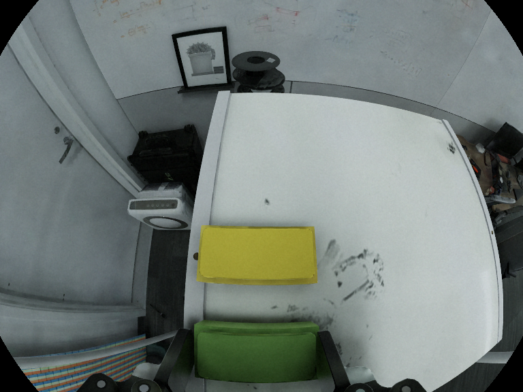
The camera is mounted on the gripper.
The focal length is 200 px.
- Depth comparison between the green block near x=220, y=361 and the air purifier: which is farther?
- the air purifier
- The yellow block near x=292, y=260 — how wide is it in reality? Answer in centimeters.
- 3.2 cm
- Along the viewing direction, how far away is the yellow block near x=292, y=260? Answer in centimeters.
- 9.8 cm
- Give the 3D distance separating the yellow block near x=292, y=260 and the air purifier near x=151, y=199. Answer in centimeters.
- 127.4 cm
